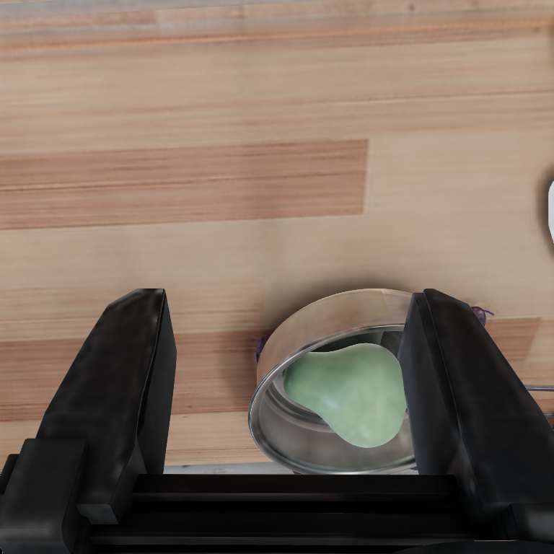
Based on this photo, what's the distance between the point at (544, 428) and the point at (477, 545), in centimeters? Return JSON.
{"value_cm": 2.6}
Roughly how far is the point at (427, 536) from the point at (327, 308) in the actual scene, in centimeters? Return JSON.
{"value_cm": 12.3}
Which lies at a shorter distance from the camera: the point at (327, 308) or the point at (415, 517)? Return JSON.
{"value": "point at (415, 517)"}
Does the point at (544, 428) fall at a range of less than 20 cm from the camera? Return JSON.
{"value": true}
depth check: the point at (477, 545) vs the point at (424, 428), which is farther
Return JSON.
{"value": "point at (424, 428)"}
